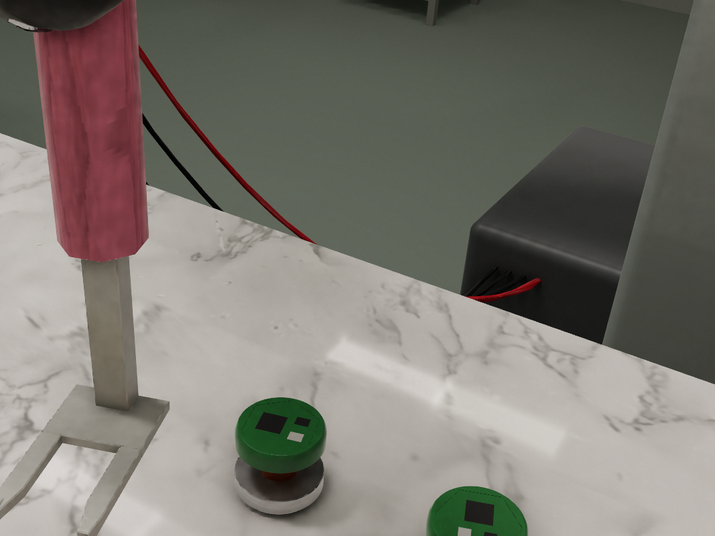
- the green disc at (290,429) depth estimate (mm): 311
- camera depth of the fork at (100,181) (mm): 192
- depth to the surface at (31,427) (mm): 343
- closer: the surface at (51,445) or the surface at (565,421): surface at (51,445)
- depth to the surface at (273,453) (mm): 300
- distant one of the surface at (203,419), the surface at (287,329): surface at (287,329)
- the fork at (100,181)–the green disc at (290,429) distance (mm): 144
